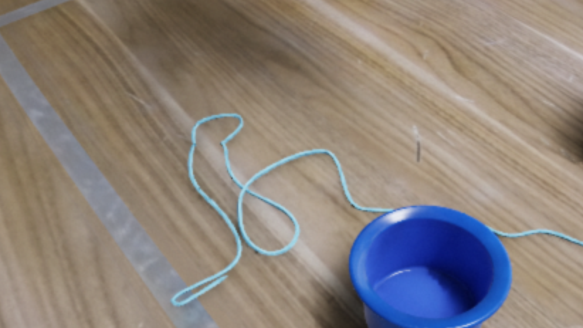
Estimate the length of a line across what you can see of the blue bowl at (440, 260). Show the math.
Real size ≈ 7.9 cm
Opposite edges: (363, 230), (482, 323)
Apparent size = √((482 - 363)² + (323 - 230)²) = 151 px
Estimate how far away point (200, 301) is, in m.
0.388
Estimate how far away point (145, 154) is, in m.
0.479
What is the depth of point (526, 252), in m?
0.392
